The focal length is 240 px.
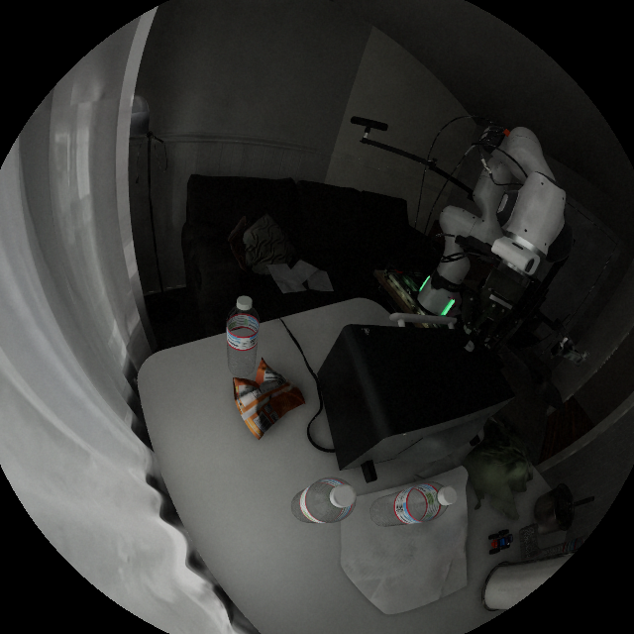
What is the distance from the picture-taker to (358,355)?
1.184 feet

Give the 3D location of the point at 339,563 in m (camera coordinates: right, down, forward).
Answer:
(0.038, 0.417, 0.254)

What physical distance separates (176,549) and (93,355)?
29.1 cm

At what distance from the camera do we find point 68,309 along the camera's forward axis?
0.567 ft

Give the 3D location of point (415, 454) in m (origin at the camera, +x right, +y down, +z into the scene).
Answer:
(0.177, 0.246, 0.359)

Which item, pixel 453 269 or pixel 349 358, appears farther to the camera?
pixel 453 269

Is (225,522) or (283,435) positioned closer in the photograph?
(225,522)

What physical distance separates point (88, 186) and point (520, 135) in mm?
901

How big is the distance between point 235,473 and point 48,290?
394 mm

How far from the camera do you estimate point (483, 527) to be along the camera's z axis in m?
0.305

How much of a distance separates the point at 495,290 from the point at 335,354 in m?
0.311

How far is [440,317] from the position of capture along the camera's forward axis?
0.494m

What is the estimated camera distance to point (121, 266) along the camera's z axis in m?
0.351

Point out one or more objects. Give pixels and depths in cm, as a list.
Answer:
- green cloth (494, 454): 42.5 cm
- orange snack bag (262, 405): 42.1 cm
- toaster oven (381, 415): 28.6 cm
- water bottle (310, 506): 22.1 cm

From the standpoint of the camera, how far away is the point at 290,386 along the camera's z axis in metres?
0.475

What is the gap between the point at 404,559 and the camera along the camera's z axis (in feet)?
0.841

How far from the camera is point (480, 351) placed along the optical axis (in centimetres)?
44.9
